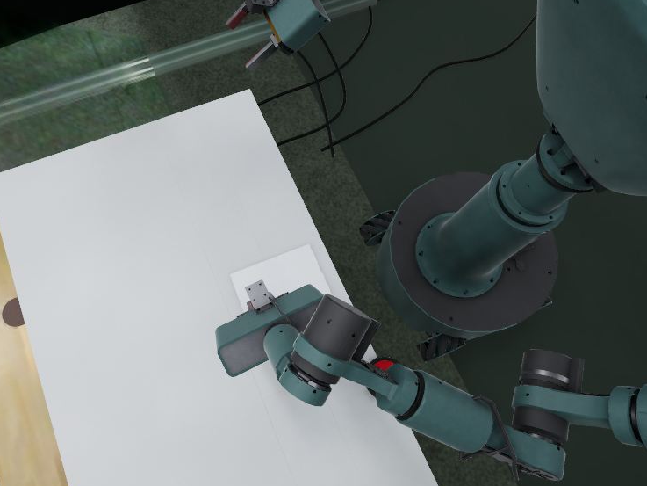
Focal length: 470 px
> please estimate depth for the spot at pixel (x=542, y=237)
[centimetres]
About 136.3 centimeters
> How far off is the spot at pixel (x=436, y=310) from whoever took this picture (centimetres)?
About 127.3 centimeters
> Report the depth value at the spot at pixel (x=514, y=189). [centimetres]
About 89.6 centimeters
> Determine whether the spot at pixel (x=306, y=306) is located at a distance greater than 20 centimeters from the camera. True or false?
True
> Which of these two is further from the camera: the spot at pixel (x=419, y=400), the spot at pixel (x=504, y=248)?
The spot at pixel (x=504, y=248)
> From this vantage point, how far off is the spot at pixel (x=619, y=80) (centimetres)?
About 43.8 centimeters
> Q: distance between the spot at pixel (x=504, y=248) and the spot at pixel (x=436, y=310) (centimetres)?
About 32.0 centimeters
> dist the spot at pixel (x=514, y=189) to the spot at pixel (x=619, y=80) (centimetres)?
About 46.9 centimeters
